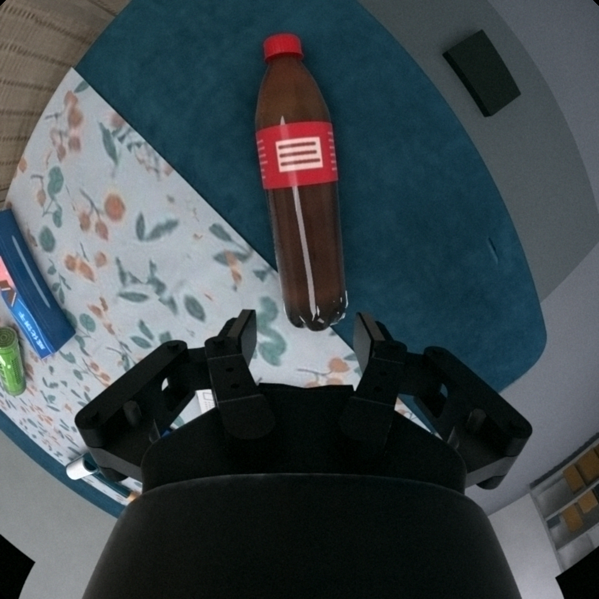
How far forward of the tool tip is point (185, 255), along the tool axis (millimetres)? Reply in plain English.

About 128 mm along the axis.

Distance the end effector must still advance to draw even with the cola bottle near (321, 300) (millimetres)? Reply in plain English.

Close to 77 mm.

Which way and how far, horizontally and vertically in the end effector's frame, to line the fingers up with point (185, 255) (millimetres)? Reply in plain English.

In the end effector's frame, pointing the fingers straight at point (185, 255) calls for a shift of 121 mm left and 19 mm up.

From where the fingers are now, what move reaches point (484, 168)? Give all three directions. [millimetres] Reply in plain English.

It's 179 mm right, 116 mm up and 117 mm forward.

